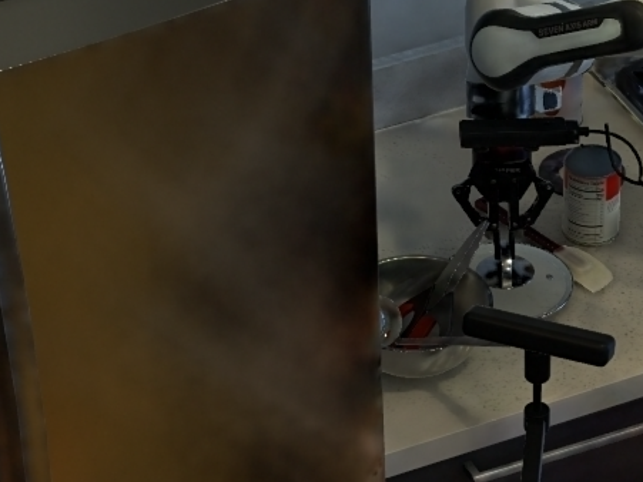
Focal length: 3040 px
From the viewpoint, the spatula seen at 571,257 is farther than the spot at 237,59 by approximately 3.3 feet.
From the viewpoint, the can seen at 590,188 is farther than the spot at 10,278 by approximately 3.4 feet.
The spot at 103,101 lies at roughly 9.4 feet from the camera.
